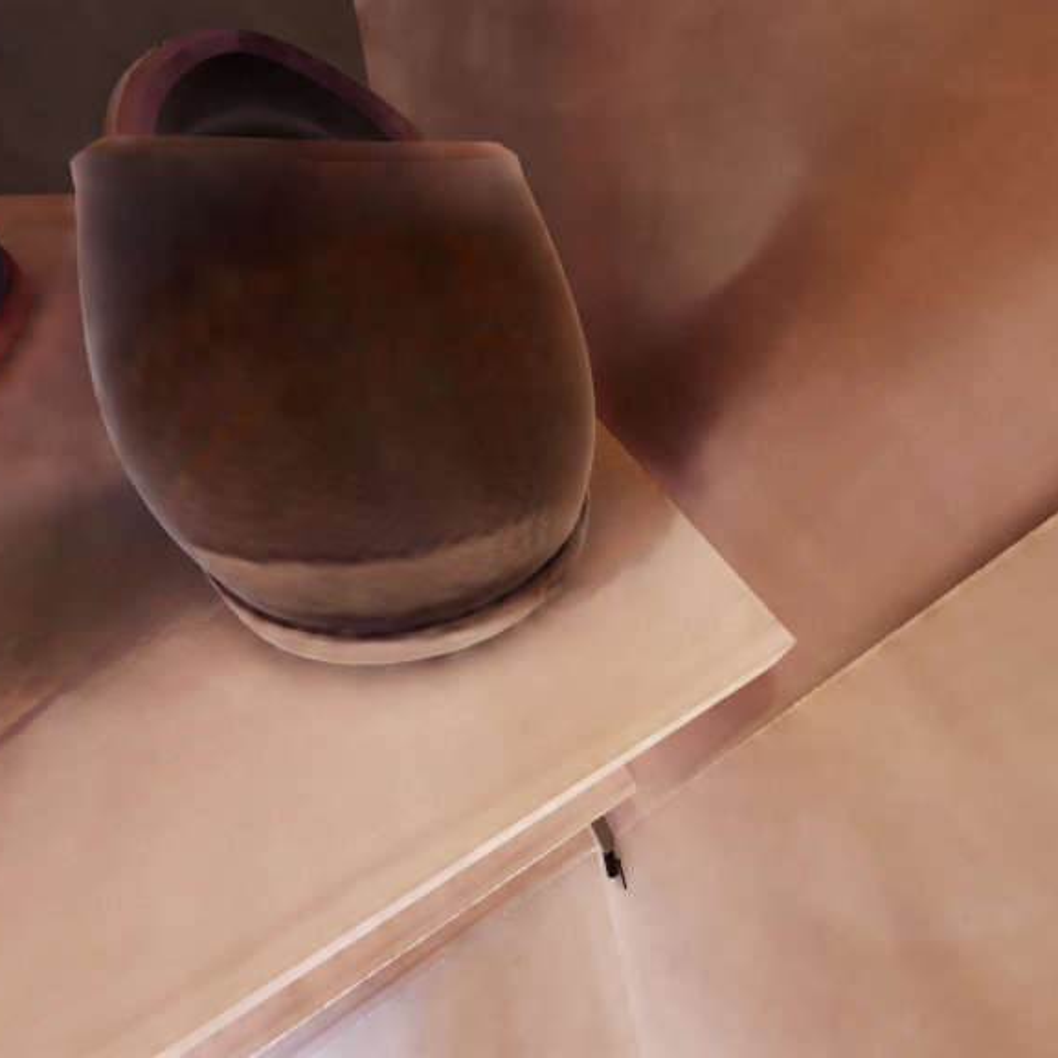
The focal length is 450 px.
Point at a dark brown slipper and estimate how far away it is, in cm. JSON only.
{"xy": [283, 392], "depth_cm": 4.6}
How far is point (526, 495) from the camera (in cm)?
7.1
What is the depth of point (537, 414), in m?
0.063
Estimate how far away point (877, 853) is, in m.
0.089
